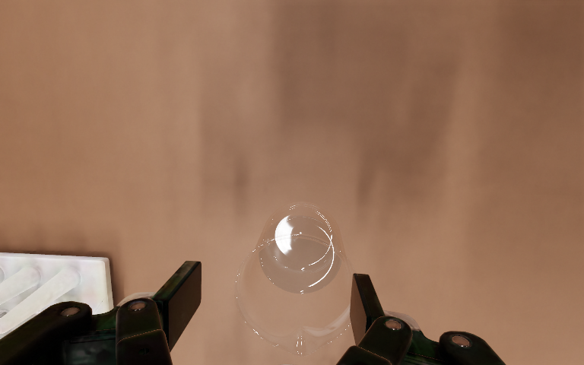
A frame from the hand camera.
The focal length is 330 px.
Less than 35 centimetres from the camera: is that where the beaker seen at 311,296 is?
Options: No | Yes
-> Yes
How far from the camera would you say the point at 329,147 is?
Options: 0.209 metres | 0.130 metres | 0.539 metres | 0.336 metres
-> 0.209 metres
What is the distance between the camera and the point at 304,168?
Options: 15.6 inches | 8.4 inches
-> 8.4 inches
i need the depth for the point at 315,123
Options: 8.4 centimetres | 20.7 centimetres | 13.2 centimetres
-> 20.7 centimetres
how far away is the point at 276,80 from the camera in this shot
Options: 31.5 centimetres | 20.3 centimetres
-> 20.3 centimetres
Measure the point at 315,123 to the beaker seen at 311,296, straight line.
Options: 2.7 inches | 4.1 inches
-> 4.1 inches
